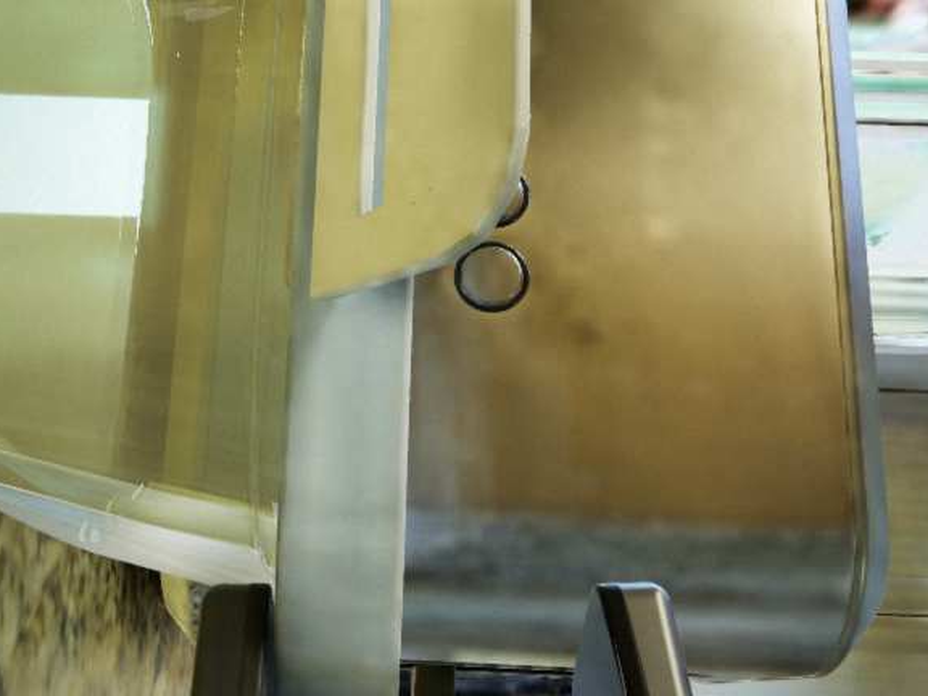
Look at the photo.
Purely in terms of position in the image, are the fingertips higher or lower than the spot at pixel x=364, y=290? Lower.
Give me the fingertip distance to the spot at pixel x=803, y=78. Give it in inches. 10.0
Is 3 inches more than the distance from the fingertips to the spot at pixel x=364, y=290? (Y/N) Y.
